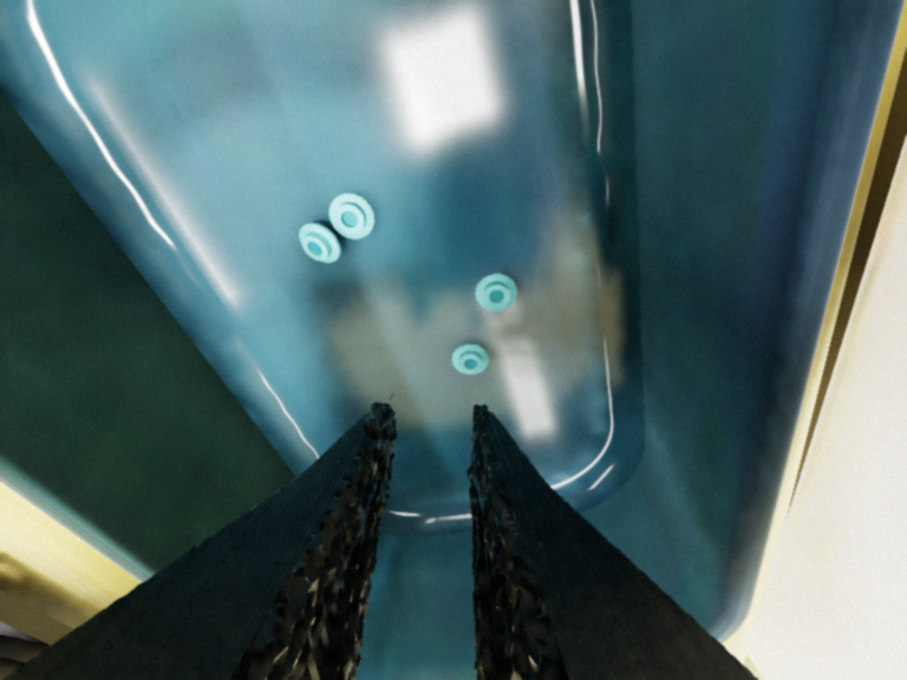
The light turquoise round disc at (476, 358) appears at a camera distance of 4.7in.
Moving straight along its axis, the tool tip reaches the level of the spot at pixel (138, 188) after 1.3in.
The arm's lateral step to align the jaws with the light turquoise round disc at (476, 358) is 0.5in right.
The side-to-side move that centers the gripper on the spot at pixel (98, 250) is 3.2in left.
Laterally, the spot at pixel (378, 556) lies away from the gripper tips by 1.0in left.
Relative to the jaws, the side-to-side position of the spot at pixel (138, 188) is 3.0in left.
